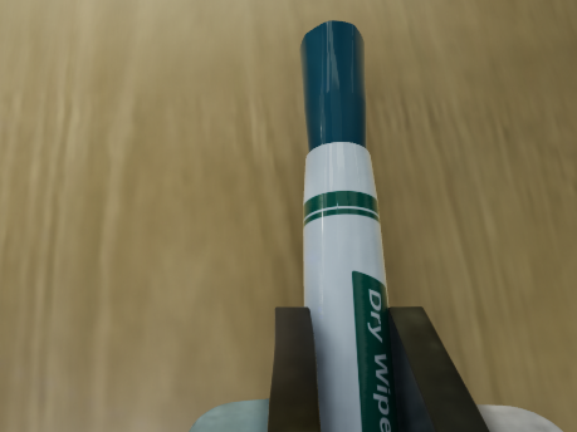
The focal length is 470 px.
Work out how far the point at (126, 210) is from the camera's viewpoint.
A: 16.0 centimetres
B: 9.3 centimetres

A

depth of the point at (67, 258)
A: 15.7 centimetres
B: 3.9 centimetres
C: 7.8 centimetres
D: 1.9 centimetres

A

What depth would a depth sensor at the camera report for the point at (226, 249)?
A: 27.2 centimetres
B: 15.5 centimetres
C: 47.7 centimetres

B

quick q: the point at (391, 244) under 40 centimetres from the cam?
A: No
B: Yes

B

Depth reading at the point at (157, 325)?
A: 64.6 centimetres
B: 39.6 centimetres
C: 24.3 centimetres
D: 14.9 centimetres

D

Give the depth of the point at (147, 135) relative to the camera.
A: 16.7 centimetres
B: 7.9 centimetres

A

How far away does the point at (177, 266) sit from the point where this was shot?
A: 15.4 centimetres
B: 7.4 centimetres

A

In three-dimensional space, how far apart are the point at (126, 210) and the point at (67, 258), in cm?

2.5 centimetres

